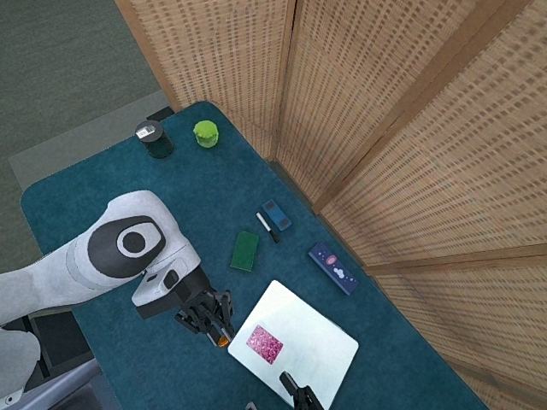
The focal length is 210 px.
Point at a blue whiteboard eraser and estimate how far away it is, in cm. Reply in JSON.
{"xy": [271, 208], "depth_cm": 69.0}
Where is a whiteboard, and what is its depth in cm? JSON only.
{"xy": [327, 355], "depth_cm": 58.3}
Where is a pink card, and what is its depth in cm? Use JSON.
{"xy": [267, 342], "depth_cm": 58.0}
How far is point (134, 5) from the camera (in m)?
0.52
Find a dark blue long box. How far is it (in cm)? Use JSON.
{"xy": [337, 272], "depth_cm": 62.6}
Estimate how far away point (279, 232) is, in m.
0.69
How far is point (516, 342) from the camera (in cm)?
70.7
